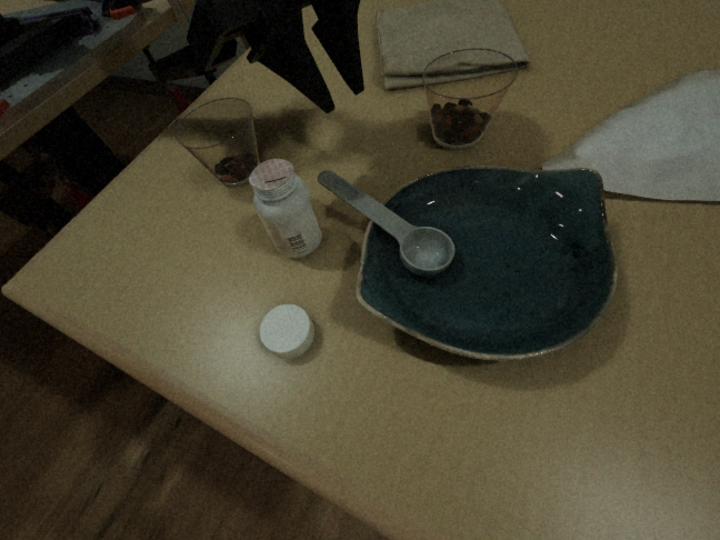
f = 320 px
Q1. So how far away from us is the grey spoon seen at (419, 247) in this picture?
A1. Roughly 11 inches

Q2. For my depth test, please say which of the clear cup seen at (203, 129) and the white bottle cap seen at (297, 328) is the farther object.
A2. The clear cup

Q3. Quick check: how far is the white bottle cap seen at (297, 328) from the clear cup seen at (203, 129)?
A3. Roughly 11 inches

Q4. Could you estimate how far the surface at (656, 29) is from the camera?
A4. Roughly 18 inches

